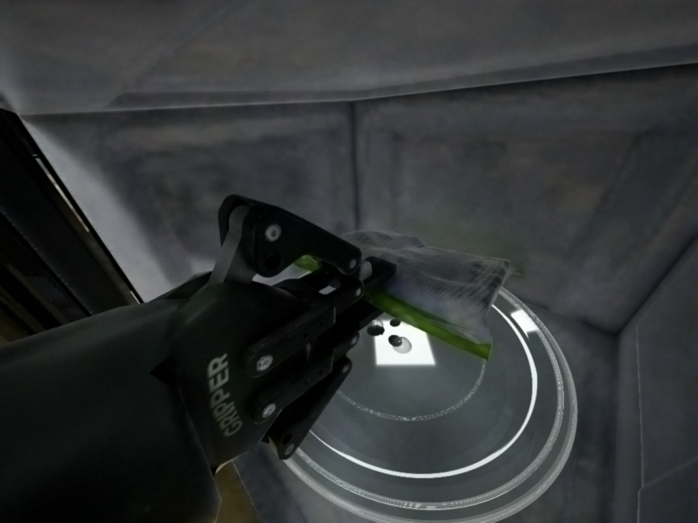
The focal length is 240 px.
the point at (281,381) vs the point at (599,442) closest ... The point at (281,381)
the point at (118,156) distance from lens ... 0.158 metres
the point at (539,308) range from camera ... 0.221 metres
